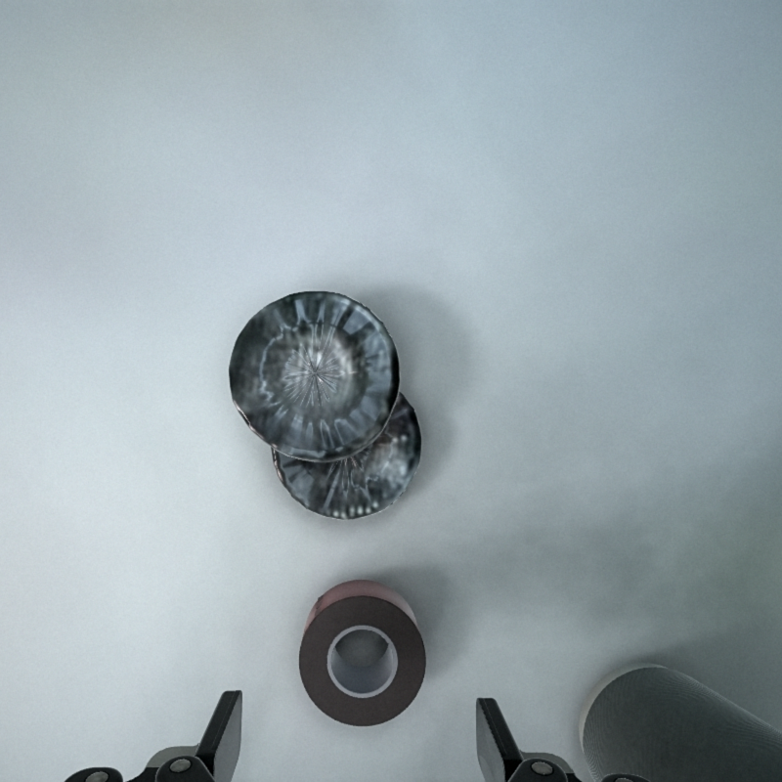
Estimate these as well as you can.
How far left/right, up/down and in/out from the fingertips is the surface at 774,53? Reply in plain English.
I'd say 8.1 inches right, 11.1 inches up and 2.4 inches forward.
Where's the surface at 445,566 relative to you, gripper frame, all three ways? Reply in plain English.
1.6 inches right, 1.3 inches up and 2.4 inches forward in the gripper frame.
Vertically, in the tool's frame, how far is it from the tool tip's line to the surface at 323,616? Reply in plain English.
It's 0.8 inches up.
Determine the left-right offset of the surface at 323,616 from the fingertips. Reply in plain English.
Roughly 0.6 inches left.
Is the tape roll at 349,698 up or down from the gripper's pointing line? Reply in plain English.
To aim directly at the tape roll at 349,698, the end effector must shift, in its own frame, down.
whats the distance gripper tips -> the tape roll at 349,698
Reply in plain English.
Approximately 1.4 inches.
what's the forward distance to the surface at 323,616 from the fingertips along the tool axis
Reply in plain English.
About 1.3 inches, forward only.
